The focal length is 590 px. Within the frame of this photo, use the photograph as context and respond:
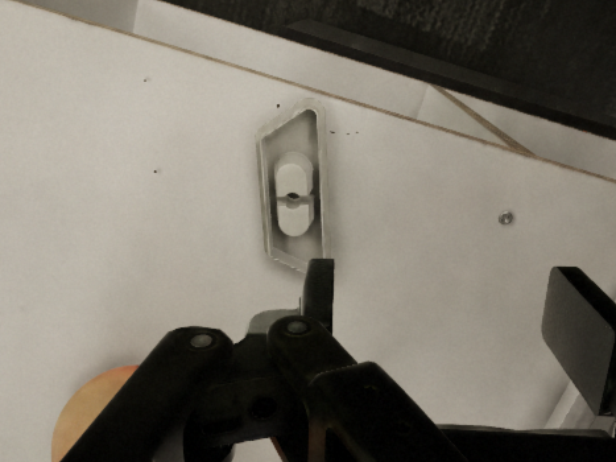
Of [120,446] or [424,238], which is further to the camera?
[424,238]

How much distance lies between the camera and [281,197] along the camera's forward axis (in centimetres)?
30.3

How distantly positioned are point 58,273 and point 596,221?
0.29 m

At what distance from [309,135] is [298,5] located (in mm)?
850

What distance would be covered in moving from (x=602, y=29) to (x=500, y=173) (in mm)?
932

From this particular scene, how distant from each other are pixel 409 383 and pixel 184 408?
0.26m

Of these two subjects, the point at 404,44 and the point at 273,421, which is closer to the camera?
the point at 273,421

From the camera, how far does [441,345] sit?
1.091 feet

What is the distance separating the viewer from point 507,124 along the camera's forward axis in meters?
0.59

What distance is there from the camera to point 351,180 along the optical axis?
11.88 inches

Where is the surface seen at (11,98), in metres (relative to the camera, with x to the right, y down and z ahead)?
(-0.146, -0.065, 0.294)

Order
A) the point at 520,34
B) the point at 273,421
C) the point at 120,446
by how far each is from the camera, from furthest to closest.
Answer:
the point at 520,34 → the point at 273,421 → the point at 120,446

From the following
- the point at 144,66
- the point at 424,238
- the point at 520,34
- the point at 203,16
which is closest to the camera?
the point at 144,66

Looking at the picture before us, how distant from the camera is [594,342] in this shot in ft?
0.44

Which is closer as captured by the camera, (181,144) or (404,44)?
(181,144)

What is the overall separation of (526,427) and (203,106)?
0.849ft

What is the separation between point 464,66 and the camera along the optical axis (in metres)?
1.09

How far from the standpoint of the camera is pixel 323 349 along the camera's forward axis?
0.363ft

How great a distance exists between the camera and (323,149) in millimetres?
293

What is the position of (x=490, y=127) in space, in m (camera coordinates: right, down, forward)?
(0.113, -0.064, 0.368)

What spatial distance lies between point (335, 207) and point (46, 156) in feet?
0.49

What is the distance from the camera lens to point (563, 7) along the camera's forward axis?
1046 mm

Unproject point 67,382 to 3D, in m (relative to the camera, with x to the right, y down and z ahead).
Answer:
(-0.141, 0.089, 0.350)
